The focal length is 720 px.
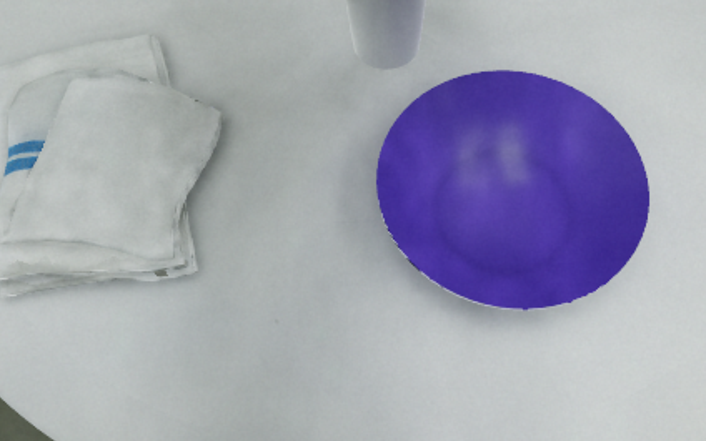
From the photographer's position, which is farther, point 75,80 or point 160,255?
point 75,80

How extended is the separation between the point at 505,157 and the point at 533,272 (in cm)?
10.5

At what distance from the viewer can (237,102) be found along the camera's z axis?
633 mm

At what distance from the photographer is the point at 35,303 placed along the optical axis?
56.0 cm

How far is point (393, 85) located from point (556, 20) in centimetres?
17.0

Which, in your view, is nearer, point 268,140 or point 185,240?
point 185,240

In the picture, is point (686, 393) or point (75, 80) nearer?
point (686, 393)

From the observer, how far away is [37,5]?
2.267 ft

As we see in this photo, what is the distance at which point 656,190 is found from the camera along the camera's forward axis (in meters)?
0.58

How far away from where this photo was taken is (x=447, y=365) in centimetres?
52.5

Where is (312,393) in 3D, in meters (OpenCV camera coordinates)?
(-0.029, 0.123, 0.521)

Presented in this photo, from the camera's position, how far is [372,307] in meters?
0.55

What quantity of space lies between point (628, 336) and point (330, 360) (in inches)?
8.64

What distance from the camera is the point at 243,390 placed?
0.52 metres

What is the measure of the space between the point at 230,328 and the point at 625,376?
289mm

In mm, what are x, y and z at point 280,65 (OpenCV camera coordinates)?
(-65, -140, 648)

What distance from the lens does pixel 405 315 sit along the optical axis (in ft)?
1.78

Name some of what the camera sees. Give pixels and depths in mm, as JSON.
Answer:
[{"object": "white towels", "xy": [149, 64], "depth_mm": 636}, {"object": "purple dish", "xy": [527, 188], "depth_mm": 580}, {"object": "white towel", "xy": [110, 165], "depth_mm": 577}]
